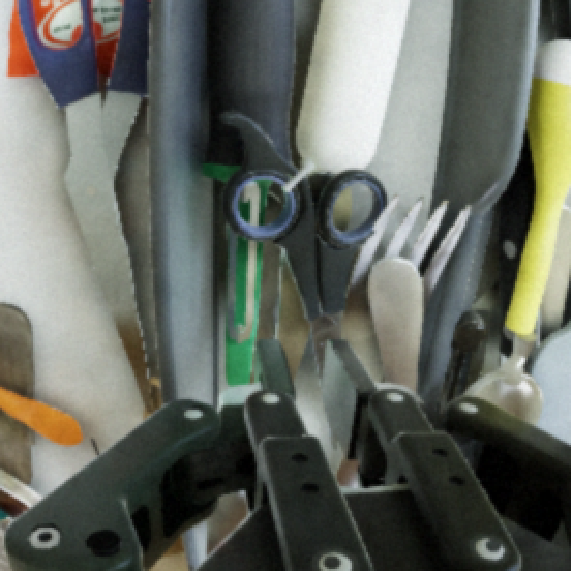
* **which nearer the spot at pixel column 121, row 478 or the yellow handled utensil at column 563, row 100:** spot at pixel column 121, row 478
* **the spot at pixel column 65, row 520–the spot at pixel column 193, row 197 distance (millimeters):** 128
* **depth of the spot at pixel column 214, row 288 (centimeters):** 22.3
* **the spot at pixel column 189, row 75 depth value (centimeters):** 16.4
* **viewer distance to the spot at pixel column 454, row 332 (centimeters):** 23.3
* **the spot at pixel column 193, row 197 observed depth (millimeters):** 186
